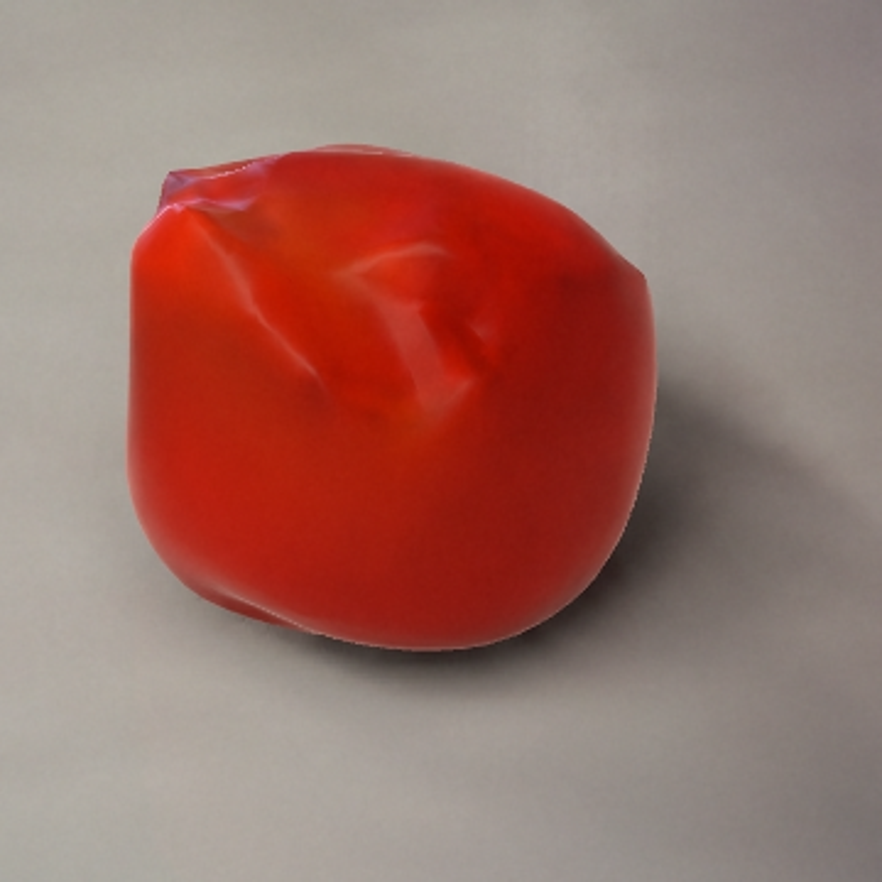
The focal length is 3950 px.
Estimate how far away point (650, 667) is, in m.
0.432
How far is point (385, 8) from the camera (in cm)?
55.3
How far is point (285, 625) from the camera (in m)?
0.439
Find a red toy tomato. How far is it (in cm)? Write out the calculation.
Pixel: (442, 439)
Edges: (127, 389), (653, 404)
Size in the image = sqrt((653 - 127)^2 + (404 - 389)^2) = 526 px
Actual size ≈ 5.7 cm
Depth = focal length * actual size / size in the image = 3950 * 5.7 / 526 = 42.8 cm
